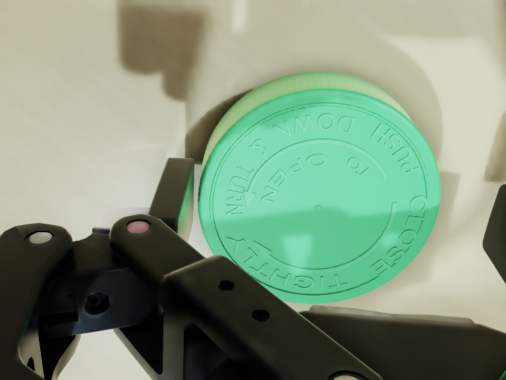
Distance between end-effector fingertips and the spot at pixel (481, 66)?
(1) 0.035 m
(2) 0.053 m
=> 2
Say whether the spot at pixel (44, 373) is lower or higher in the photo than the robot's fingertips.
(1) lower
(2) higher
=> 1
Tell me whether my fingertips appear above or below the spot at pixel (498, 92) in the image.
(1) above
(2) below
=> 2
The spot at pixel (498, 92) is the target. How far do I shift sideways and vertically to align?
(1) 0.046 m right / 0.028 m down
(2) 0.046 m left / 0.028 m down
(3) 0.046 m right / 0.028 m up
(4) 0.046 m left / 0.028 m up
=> 3
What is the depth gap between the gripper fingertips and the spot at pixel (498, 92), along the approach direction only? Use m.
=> 0.005 m
